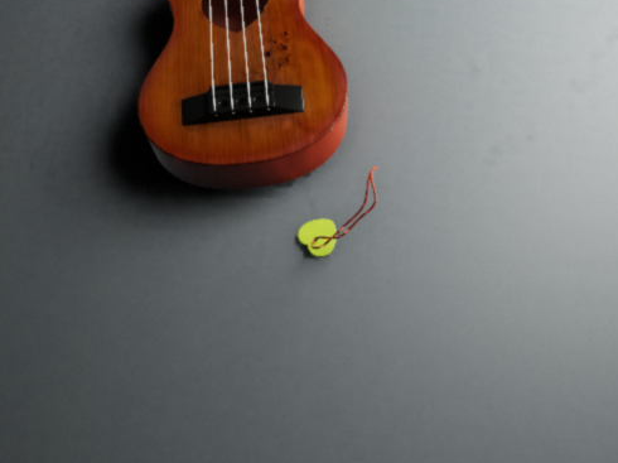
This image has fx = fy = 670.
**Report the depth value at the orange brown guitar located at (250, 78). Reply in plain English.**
The orange brown guitar located at (250, 78) is at a depth of 35.2 cm.

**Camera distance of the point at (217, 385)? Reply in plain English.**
The camera's distance to the point at (217, 385) comes out to 32.1 cm.

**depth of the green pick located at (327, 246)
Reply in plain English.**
The camera sees the green pick located at (327, 246) at a depth of 34.4 cm.

